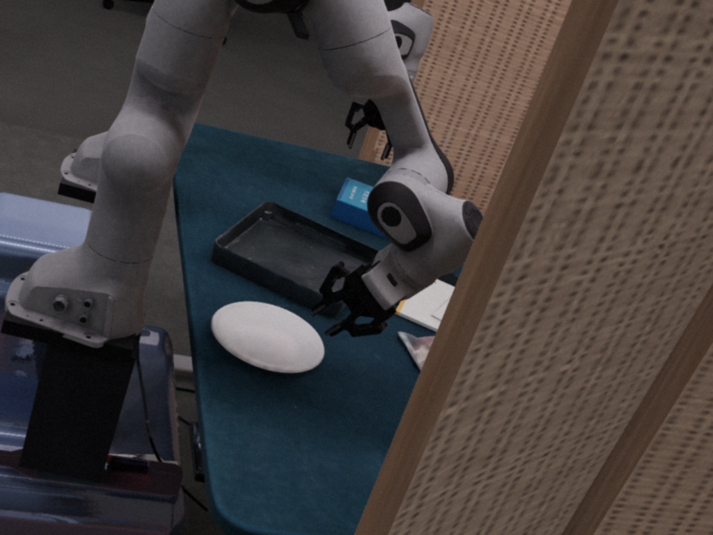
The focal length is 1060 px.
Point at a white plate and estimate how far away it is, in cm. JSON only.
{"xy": [277, 329], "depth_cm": 192.4}
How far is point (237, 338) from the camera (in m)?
1.855
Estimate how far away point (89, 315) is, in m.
1.671
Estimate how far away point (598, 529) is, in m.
1.461
